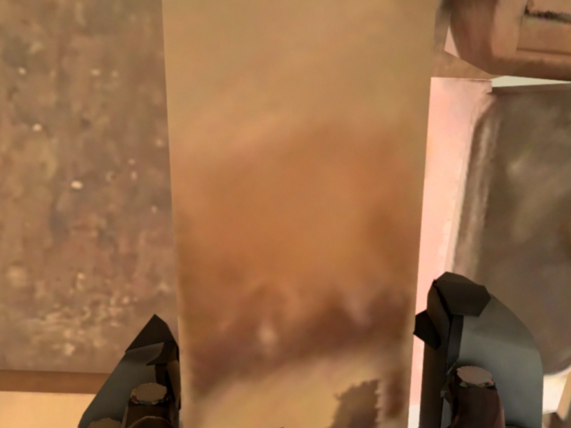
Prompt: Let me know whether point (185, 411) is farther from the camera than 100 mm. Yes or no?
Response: Yes

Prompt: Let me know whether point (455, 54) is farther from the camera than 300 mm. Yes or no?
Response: Yes

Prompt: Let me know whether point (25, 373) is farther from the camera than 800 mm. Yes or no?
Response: No

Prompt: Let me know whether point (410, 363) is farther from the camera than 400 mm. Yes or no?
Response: No

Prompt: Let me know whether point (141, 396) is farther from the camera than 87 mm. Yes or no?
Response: Yes

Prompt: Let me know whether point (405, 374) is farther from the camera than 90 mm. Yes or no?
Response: Yes

